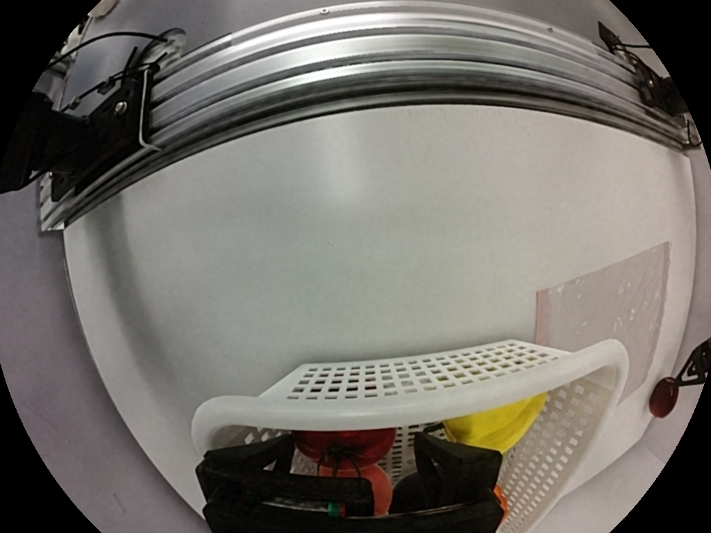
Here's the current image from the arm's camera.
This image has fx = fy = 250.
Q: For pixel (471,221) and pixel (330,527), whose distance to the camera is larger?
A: Pixel (471,221)
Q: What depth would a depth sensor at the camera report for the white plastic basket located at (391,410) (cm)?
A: About 8.4 centimetres
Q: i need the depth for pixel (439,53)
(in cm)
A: About 14.5 centimetres
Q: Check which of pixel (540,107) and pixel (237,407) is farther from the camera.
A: Pixel (540,107)
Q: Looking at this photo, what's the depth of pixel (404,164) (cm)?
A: About 17.0 centimetres
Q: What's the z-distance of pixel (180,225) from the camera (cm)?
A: About 18.0 centimetres
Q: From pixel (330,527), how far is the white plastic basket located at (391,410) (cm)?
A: About 4.9 centimetres
